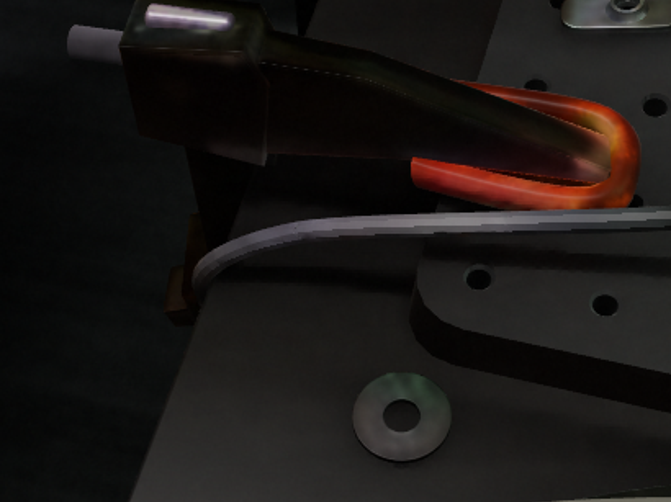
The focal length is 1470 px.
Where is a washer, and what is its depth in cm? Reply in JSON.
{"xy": [377, 401], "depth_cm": 30.0}
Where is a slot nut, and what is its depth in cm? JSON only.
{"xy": [604, 22], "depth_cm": 32.1}
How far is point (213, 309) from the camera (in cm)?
31.9
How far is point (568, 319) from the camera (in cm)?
29.0
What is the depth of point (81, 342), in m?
1.32
